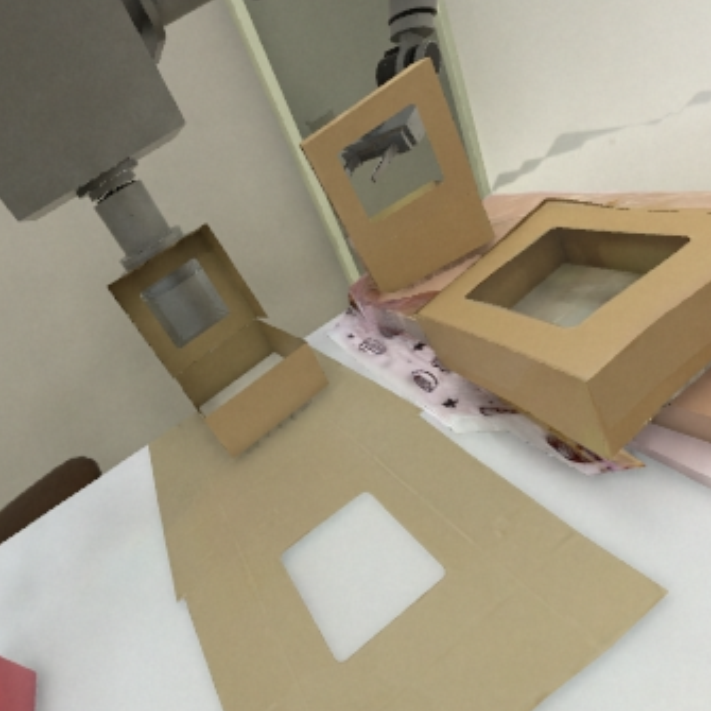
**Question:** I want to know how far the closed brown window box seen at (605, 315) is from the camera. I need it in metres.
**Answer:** 0.304 m

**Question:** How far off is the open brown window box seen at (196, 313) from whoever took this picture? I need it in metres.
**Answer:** 0.569 m

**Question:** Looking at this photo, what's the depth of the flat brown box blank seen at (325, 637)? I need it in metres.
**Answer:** 0.298 m

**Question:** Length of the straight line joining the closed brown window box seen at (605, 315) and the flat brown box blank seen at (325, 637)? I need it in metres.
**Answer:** 0.284 m

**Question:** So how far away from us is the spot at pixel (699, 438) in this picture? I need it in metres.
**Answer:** 0.335 m

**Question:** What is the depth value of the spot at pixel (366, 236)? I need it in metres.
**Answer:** 0.550 m

